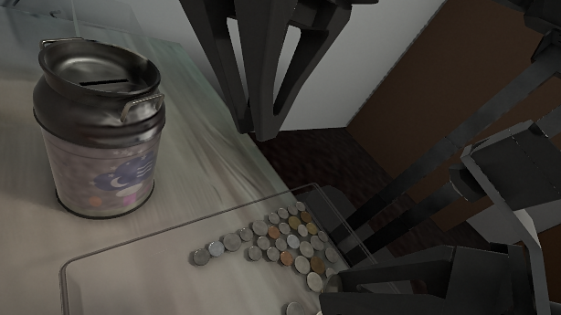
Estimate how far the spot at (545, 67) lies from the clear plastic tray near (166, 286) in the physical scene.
roughly 77.6 cm

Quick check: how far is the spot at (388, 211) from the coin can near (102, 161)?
roughly 195.0 cm

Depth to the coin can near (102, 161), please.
roughly 19.4 cm

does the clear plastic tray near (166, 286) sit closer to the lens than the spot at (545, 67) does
yes

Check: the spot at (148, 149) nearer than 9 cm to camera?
no

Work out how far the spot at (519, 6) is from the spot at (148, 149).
roughly 66.7 cm

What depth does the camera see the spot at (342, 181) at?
roughly 181.9 cm

